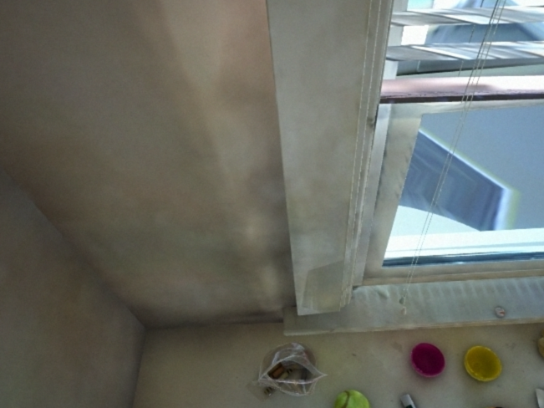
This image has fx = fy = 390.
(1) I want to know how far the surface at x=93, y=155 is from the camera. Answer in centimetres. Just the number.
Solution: 45.6
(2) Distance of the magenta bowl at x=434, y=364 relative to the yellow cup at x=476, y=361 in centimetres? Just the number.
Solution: 8.0
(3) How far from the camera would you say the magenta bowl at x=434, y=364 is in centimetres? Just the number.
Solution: 73.9
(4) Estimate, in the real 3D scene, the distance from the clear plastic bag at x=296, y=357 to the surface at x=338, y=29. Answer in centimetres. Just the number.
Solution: 56.5
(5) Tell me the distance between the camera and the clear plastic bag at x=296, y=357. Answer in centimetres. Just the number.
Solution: 70.0
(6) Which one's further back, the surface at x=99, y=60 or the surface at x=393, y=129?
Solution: surface at x=393, y=129
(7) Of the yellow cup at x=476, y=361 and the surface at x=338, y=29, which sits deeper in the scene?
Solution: yellow cup at x=476, y=361
